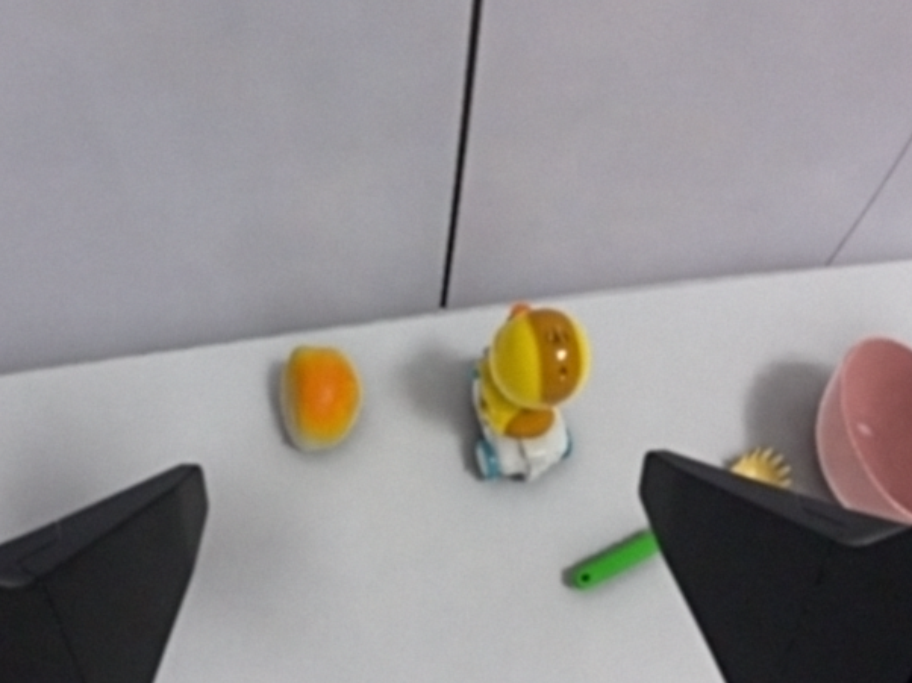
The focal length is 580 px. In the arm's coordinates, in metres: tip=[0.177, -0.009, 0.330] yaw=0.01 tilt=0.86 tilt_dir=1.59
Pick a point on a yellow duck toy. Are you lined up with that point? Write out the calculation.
Yellow duck toy: at (534, 356)
Spot straight below the gripper: (402, 622)
Error right in the image ≈ 0.064 m
Error up in the image ≈ 0.108 m
Image right, in the arm's axes = (cos(yaw), sin(yaw)) = (cos(0.01), sin(0.01)) = (1.000, 0.010)
Image up, in the arm's axes = (-sin(yaw), cos(yaw)) = (-0.010, 1.000)
Move = error right × image right + error up × image up = 0.064 × (1.000, 0.010) + 0.108 × (-0.010, 1.000) = (0.063, 0.109) m
Target = tip + move = (0.177, -0.009) + (0.063, 0.109) = (0.240, 0.100) m
Length of the move = √(0.063² + 0.109²) = 0.126 m
Lined up (within 0.02 m)? 0.126 ≥ 0.02, so no
